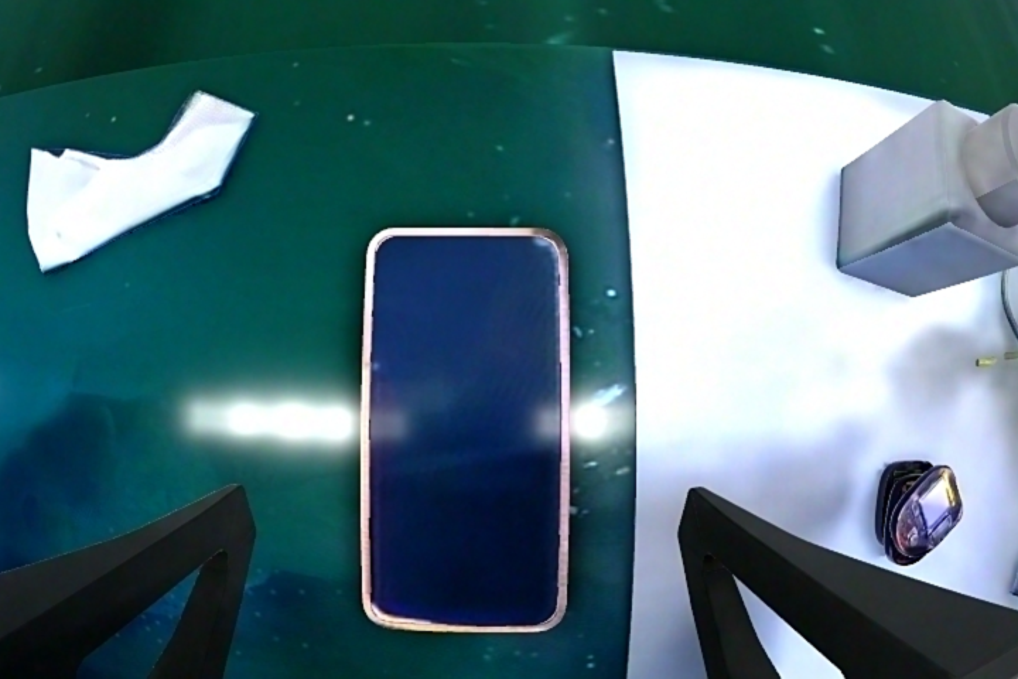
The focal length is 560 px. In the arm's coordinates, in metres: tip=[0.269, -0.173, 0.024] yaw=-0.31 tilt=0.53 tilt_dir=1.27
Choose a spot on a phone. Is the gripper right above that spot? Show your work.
Phone: pixel (455, 403)
Where the gripper would land: (472, 462)
Offset right in the image ≈ -0.006 m
Offset up in the image ≈ 0.022 m
Image right, in the arm's axes = (cos(yaw), sin(yaw)) = (cos(-0.31), sin(-0.31)) = (0.952, -0.305)
Image up, in the arm's axes = (-sin(yaw), cos(yaw)) = (0.305, 0.952)
Move = offset right * image right + offset up * image up = -0.006 * (0.952, -0.305) + 0.022 * (0.305, 0.952) = (0.001, 0.023) m
Goal = tip + move = (0.269, -0.173) + (0.001, 0.023) = (0.270, -0.150) m
Distance to move = sqrt(0.001^2 + 0.023^2) = 0.023 m
Lined up (within 0.02 m)? 0.023 >= 0.02, so no
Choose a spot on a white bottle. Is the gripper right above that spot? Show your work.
White bottle: pixel (892, 194)
Where the gripper would land: (472, 462)
Offset right in the image ≈ 0.170 m
Offset up in the image ≈ 0.095 m
Image right, in the arm's axes = (cos(yaw), sin(yaw)) = (cos(-0.31), sin(-0.31)) = (0.952, -0.305)
Image up, in the arm's axes = (-sin(yaw), cos(yaw)) = (0.305, 0.952)
Move = offset right * image right + offset up * image up = 0.170 * (0.952, -0.305) + 0.095 * (0.305, 0.952) = (0.191, 0.039) m
Goal = tip + move = (0.269, -0.173) + (0.191, 0.039) = (0.460, -0.134) m
Distance to move = sqrt(0.191^2 + 0.039^2) = 0.195 m
Lined up (within 0.02 m)? 0.195 >= 0.02, so no
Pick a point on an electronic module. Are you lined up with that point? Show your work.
Electronic module: pixel (916, 529)
Where the gripper would land: (472, 462)
Offset right in the image ≈ 0.190 m
Offset up in the image ≈ -0.046 m
Image right, in the arm's axes = (cos(yaw), sin(yaw)) = (cos(-0.31), sin(-0.31)) = (0.952, -0.305)
Image up, in the arm's axes = (-sin(yaw), cos(yaw)) = (0.305, 0.952)
Move = offset right * image right + offset up * image up = 0.190 * (0.952, -0.305) + (-0.046) * (0.305, 0.952) = (0.167, -0.102) m
Goal = tip + move = (0.269, -0.173) + (0.167, -0.102) = (0.436, -0.275) m
Distance to move = sqrt(0.167^2 + (-0.102)^2) = 0.196 m
Lined up (within 0.02 m)? 0.196 >= 0.02, so no
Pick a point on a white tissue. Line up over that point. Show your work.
White tissue: pixel (129, 197)
Where the gripper would land: (472, 462)
Offset right in the image ≈ -0.165 m
Offset up in the image ≈ 0.111 m
Image right, in the arm's axes = (cos(yaw), sin(yaw)) = (cos(-0.31), sin(-0.31)) = (0.952, -0.305)
Image up, in the arm's axes = (-sin(yaw), cos(yaw)) = (0.305, 0.952)
Move = offset right * image right + offset up * image up = -0.165 * (0.952, -0.305) + 0.111 * (0.305, 0.952) = (-0.123, 0.156) m
Goal = tip + move = (0.269, -0.173) + (-0.123, 0.156) = (0.146, -0.017) m
Distance to move = sqrt((-0.123)^2 + 0.156^2) = 0.199 m
Lined up already (within 0.02 m)? 0.199 >= 0.02, so no
